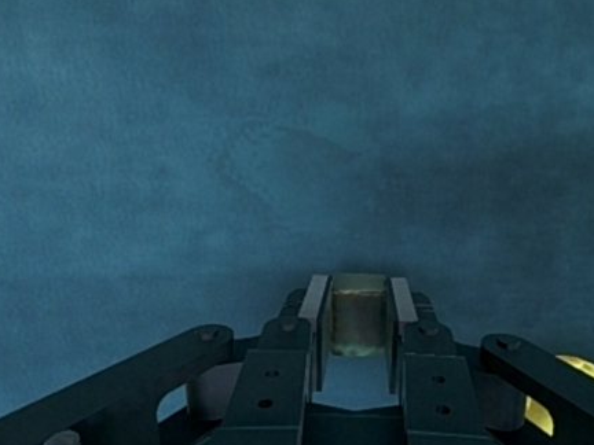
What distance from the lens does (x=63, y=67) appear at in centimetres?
17.9

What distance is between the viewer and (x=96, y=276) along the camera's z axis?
7.72 inches

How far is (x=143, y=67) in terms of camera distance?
17.5cm

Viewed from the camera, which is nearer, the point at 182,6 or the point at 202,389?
the point at 202,389

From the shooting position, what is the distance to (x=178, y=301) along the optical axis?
0.636 ft

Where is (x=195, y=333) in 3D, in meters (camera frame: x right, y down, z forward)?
(-0.023, 0.026, 0.114)

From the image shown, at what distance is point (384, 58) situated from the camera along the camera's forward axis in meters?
0.162

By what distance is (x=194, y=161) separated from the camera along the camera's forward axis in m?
0.180

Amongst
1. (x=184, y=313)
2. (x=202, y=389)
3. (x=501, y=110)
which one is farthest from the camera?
(x=184, y=313)

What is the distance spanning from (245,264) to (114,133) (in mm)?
67

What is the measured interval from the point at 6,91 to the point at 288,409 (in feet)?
0.551

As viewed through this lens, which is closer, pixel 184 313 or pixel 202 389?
pixel 202 389

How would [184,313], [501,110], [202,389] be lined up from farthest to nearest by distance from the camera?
[184,313] > [501,110] > [202,389]

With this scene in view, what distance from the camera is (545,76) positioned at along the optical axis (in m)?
0.154

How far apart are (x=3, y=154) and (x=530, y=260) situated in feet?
0.666

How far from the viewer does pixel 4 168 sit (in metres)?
0.191

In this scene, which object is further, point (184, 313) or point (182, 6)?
point (184, 313)

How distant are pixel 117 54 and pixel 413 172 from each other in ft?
0.371

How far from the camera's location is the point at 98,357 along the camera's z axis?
0.672 feet

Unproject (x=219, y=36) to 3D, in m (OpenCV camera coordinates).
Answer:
(-0.026, -0.065, 0.168)

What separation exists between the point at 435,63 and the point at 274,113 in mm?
60

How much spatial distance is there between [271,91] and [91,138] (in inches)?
2.72

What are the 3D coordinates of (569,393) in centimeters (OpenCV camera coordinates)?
(5.3, 3.3, 8.3)
